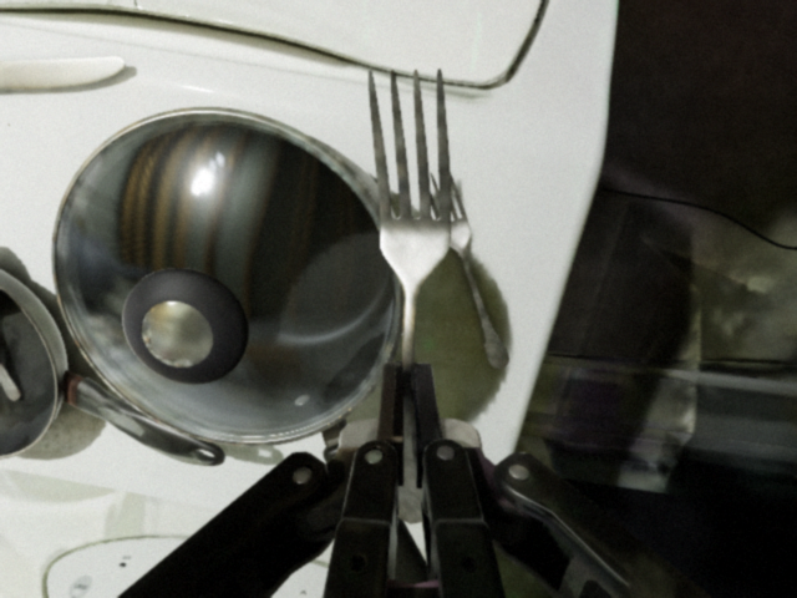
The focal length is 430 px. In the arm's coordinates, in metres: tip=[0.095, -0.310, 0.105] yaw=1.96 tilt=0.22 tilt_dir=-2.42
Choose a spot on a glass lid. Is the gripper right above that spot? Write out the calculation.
Glass lid: at (162, 241)
Spot straight below the gripper: (420, 257)
Gap right in the picture ≈ -0.120 m
Gap up in the picture ≈ 0.039 m
Picture right, in the arm's axes = (cos(yaw), sin(yaw)) = (cos(1.96), sin(1.96)) = (-0.379, 0.925)
Picture up, in the arm's axes = (-sin(yaw), cos(yaw)) = (-0.925, -0.379)
Move = gap right × picture right + gap up × picture up = -0.120 × (-0.379, 0.925) + 0.039 × (-0.925, -0.379) = (0.009, -0.126) m
Target = tip + move = (0.095, -0.310) + (0.009, -0.126) = (0.104, -0.436) m
Length of the move = √(0.009² + (-0.126)²) = 0.126 m
Lined up (within 0.02 m)? 0.126 ≥ 0.02, so no
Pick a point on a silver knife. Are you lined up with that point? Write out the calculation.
Silver knife: at (67, 72)
Spot straight below the gripper: (420, 257)
Gap right in the picture ≈ -0.265 m
Gap up in the picture ≈ 0.138 m
Picture right, in the arm's axes = (cos(yaw), sin(yaw)) = (cos(1.96), sin(1.96)) = (-0.379, 0.925)
Picture up, in the arm's axes = (-sin(yaw), cos(yaw)) = (-0.925, -0.379)
Move = gap right × picture right + gap up × picture up = -0.265 × (-0.379, 0.925) + 0.138 × (-0.925, -0.379) = (-0.027, -0.297) m
Target = tip + move = (0.095, -0.310) + (-0.027, -0.297) = (0.068, -0.607) m
Length of the move = √((-0.027)² + (-0.297)²) = 0.298 m
Lined up (within 0.02 m)? 0.298 ≥ 0.02, so no
